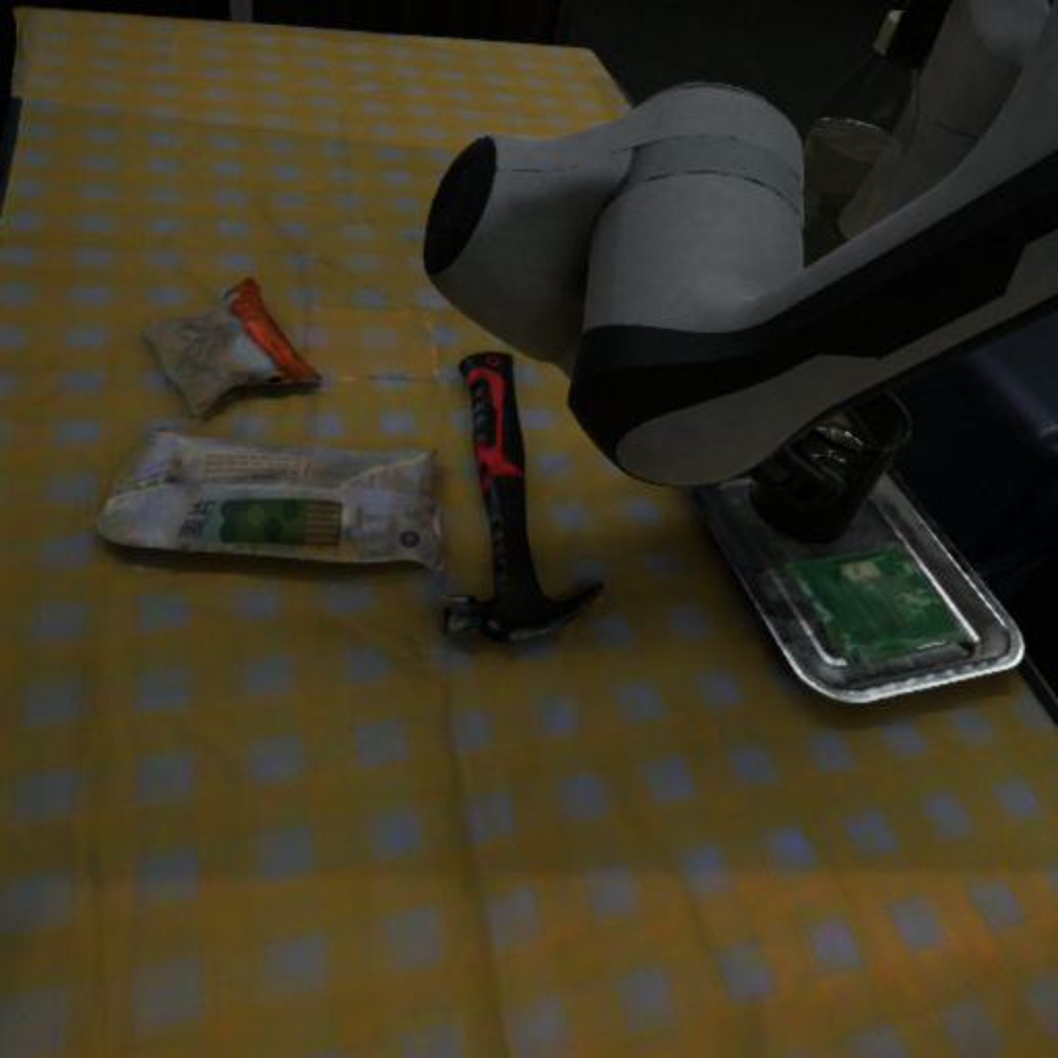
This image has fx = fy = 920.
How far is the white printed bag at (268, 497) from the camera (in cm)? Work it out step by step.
True span ≈ 21.3 cm
Edge pixels: (113, 484), (443, 512)
Span in pixels = √((443 - 113)² + (512 - 484)²) = 331 px
Depth = focal length · true span / span in pixels = 920 · 21.3 / 331 = 59.2 cm
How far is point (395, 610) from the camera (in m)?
0.581
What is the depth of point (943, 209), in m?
0.288
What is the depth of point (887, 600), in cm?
65.2
